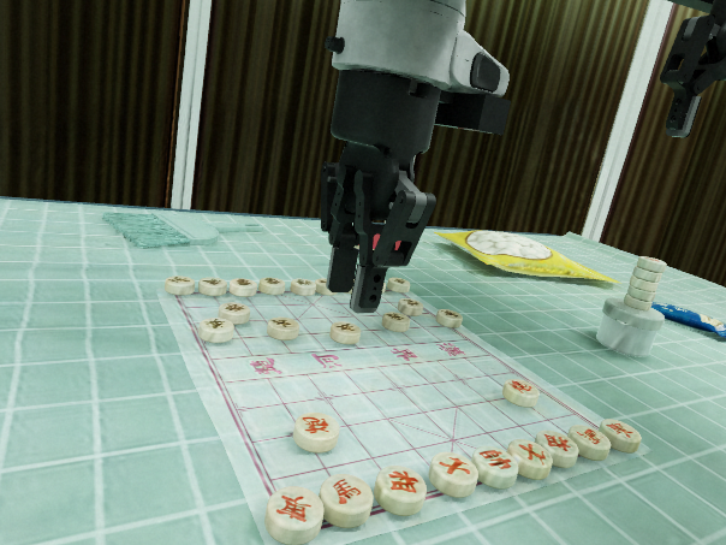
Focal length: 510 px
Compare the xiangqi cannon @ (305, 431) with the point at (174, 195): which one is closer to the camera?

the xiangqi cannon @ (305, 431)

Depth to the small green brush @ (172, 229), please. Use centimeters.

about 62.3 centimeters

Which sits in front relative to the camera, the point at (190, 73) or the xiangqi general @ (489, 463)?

the xiangqi general @ (489, 463)

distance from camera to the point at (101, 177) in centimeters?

about 105.5 centimeters

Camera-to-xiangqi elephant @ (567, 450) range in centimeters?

about 30.7 centimeters

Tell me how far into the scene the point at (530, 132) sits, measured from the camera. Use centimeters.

about 123.8 centimeters

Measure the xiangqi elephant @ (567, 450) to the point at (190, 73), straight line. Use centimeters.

about 96.0 centimeters

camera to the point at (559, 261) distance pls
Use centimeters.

about 75.2 centimeters

